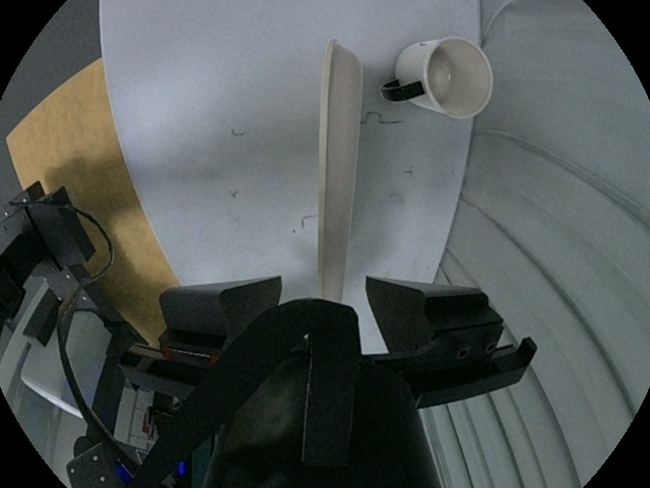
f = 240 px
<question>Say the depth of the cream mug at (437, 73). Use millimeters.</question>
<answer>247 millimeters.</answer>
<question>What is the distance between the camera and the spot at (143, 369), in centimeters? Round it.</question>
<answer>7 centimeters.</answer>
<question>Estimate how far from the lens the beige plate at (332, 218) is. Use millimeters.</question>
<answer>121 millimeters.</answer>
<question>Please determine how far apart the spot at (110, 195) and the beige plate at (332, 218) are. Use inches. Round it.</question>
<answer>17 inches.</answer>
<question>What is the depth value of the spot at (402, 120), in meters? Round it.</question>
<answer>0.29 meters.</answer>
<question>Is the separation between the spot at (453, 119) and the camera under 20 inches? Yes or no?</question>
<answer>Yes.</answer>
